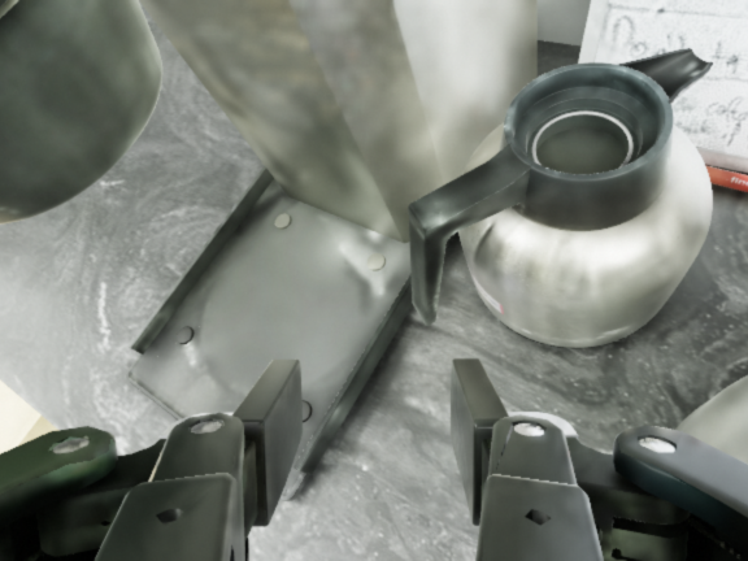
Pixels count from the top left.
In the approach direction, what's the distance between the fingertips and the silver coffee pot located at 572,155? Approximately 19.4 centimeters.
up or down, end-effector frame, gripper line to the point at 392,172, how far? Estimate: 7.3 centimeters up.
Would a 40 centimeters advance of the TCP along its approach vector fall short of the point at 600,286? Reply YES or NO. NO
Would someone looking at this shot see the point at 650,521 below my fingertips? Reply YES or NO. YES.
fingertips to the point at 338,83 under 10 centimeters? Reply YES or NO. NO
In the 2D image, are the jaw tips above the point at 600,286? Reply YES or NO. NO.
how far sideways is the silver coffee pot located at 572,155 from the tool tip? Maybe 11.8 centimeters to the right.
